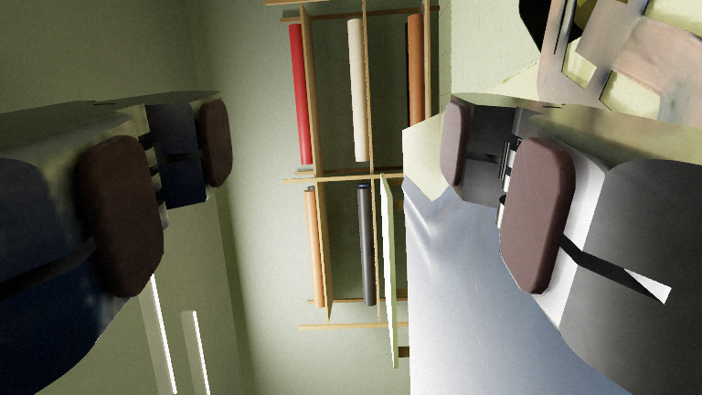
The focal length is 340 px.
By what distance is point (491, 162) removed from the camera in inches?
4.34

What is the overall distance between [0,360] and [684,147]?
101 mm

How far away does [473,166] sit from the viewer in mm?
113

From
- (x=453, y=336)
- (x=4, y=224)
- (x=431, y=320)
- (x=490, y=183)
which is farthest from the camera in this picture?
(x=431, y=320)

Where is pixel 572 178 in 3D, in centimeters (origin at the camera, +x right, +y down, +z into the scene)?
(3.7, -0.3, 5.6)

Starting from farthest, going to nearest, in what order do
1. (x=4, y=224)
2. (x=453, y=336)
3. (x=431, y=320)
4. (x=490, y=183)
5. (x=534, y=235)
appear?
1. (x=431, y=320)
2. (x=453, y=336)
3. (x=490, y=183)
4. (x=534, y=235)
5. (x=4, y=224)

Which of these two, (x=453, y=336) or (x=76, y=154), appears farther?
(x=453, y=336)

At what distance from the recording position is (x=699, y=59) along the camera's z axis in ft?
0.335

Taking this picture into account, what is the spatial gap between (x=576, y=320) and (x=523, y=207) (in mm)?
23

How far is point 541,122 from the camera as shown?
2.79 inches

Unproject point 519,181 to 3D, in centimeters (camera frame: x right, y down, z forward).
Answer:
(3.6, -0.3, 7.2)

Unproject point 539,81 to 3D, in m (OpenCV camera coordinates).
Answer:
(0.110, -0.067, 0.197)

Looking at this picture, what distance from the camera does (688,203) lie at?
0.042m

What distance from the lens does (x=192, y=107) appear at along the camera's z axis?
10.5cm

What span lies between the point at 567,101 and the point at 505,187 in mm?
106

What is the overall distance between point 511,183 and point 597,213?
26mm

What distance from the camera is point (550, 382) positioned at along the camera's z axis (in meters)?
0.204

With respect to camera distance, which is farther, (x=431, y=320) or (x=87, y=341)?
(x=431, y=320)

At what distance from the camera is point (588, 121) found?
7.0 cm

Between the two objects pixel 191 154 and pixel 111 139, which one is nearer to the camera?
pixel 111 139

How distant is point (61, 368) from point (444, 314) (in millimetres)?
511

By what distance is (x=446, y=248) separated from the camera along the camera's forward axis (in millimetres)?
459

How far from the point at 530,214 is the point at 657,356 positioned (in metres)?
0.028
